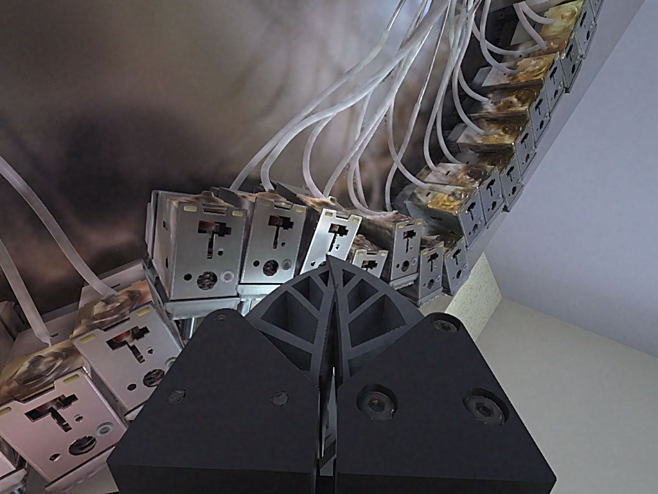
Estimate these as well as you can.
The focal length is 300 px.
Query: Checking: how far is the point at <371, 42> from my camera right now? I need it in meters.
Result: 0.19 metres
Query: Give an estimate of the distance between the box-shaped module at <493, 210> and the point at <471, 134>. I need it in meters.
Result: 0.06 metres
Query: How far is the box-shaped module at <493, 210> from me, looking through this camera? I need it in meters.
Result: 0.21 metres
Query: Checking: how far is the point at <94, 379> from the point at <328, 90>? I need it in meters.
Result: 0.15 metres
Query: From the camera's point of view, is the point at <471, 134> more than 0.45 metres away?
Result: nope
